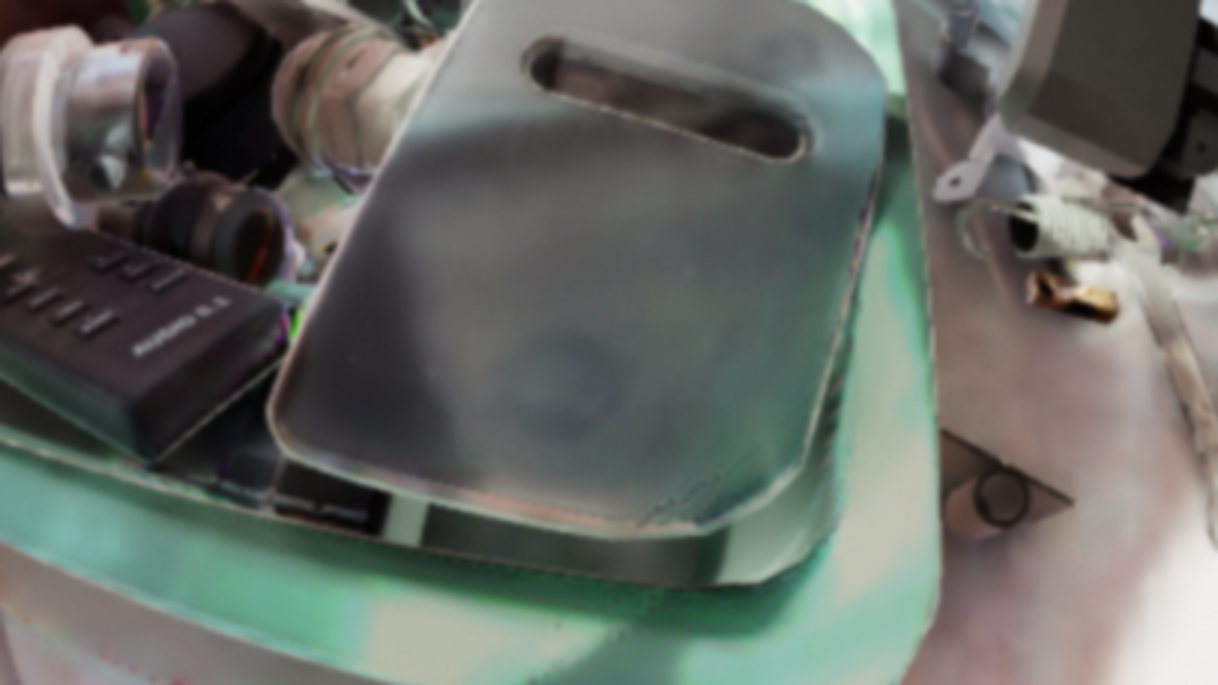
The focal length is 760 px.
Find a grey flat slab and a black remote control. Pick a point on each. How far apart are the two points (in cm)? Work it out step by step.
Grey flat slab: pixel (650, 246), depth ≈ 9.9 cm
Black remote control: pixel (163, 327), depth ≈ 11.1 cm
Gap across the image ≈ 8.7 cm
Depth gap = 11.1 − 9.9 = 1.2 cm
Distance = √(gap across the image² + depth gap²) = √(8.7² + 1.2²) = 8.8 cm
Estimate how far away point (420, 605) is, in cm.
8.2
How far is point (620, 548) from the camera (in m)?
0.154
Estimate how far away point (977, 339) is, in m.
0.203
